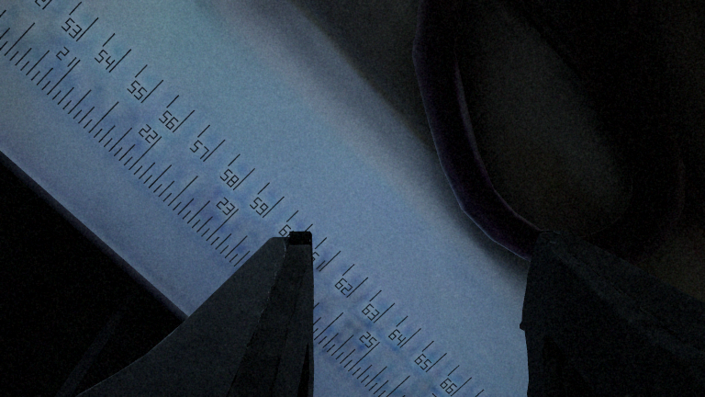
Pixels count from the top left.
In three-dimensional space, how far apart are the spot at (275, 39) and the spot at (300, 337)? No need to be exact.
Answer: 0.12 metres.
what depth is the spot at (649, 179) at
No need to be exact.
Answer: 0.18 metres.
In terms of distance to the camera, which is greater: the spot at (300, 337) or the spot at (59, 85)?
Answer: The spot at (59, 85).
What is the distance between the camera and the spot at (275, 39)? No need to be exact.
Answer: 0.17 metres.
